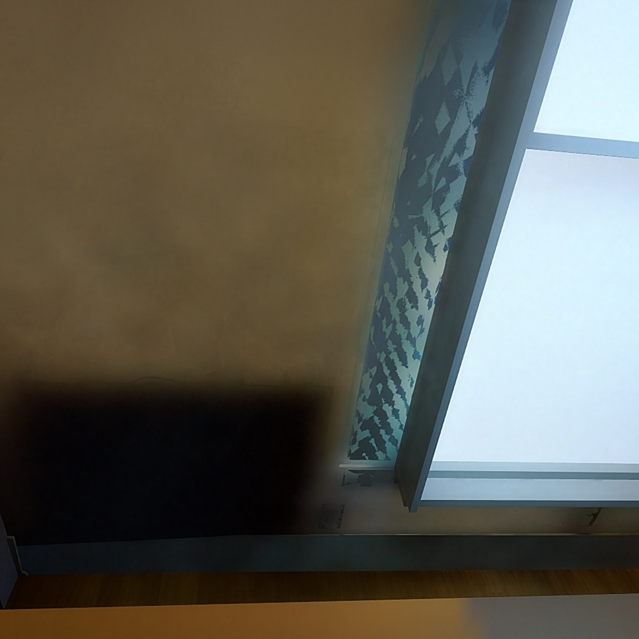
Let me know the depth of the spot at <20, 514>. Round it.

149 cm

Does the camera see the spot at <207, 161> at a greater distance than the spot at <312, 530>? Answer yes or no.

no

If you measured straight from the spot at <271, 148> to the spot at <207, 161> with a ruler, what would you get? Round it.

12 cm

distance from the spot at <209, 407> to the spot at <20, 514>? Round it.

65 cm

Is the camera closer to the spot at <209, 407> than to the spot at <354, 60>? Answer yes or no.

no

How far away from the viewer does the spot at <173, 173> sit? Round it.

103 cm

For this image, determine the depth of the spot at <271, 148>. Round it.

102 cm

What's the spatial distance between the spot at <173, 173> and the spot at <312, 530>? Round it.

112 cm

